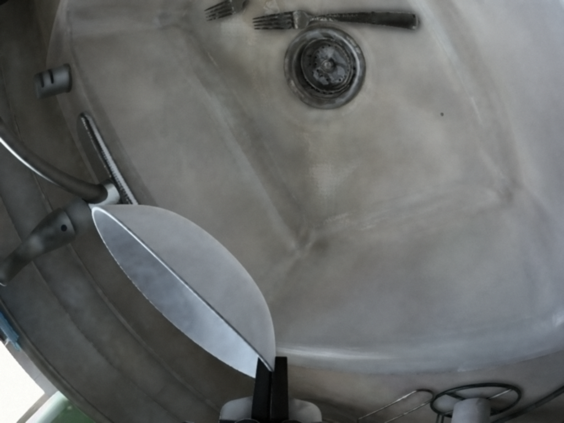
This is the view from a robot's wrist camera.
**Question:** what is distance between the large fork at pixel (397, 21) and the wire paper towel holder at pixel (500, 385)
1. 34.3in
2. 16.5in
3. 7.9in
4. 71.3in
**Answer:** 2

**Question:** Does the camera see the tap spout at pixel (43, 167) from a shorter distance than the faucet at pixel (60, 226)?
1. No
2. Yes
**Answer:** 2

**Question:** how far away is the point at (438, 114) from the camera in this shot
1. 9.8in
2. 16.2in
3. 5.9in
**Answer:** 1

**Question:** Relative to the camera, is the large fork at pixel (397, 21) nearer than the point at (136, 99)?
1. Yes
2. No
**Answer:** 1

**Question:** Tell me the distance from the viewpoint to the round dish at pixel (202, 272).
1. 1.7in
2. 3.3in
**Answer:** 2

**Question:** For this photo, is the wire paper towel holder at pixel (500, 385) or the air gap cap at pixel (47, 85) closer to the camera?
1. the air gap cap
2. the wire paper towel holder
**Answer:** 2

